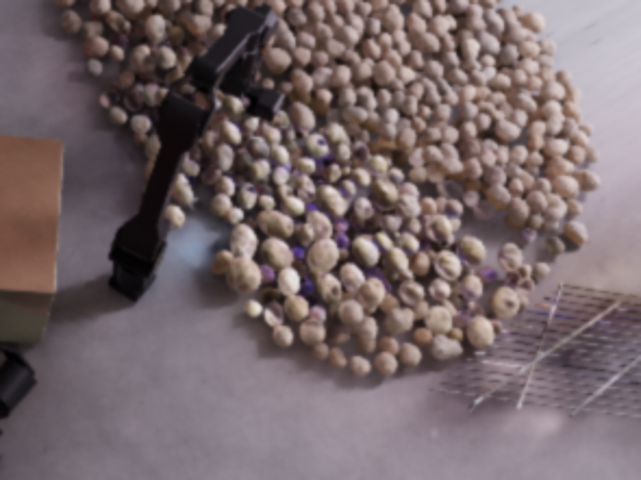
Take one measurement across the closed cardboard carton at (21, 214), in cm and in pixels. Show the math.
Physical size ≈ 36.5 cm
Edge pixels: (10, 340), (29, 137)
Size in pixels = √((29 - 10)² + (340 - 137)²) = 204 px
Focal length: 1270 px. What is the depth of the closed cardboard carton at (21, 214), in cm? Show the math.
Depth = focal length · physical size / size in pixels = 1270 · 36.5 / 204 = 227.2 cm
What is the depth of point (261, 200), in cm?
251.6
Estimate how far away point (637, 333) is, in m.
2.642
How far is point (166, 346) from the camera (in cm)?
234.7
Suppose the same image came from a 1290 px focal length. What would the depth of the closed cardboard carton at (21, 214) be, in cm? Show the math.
Depth = focal length · physical size / size in pixels = 1290 · 36.5 / 204 = 230.8 cm
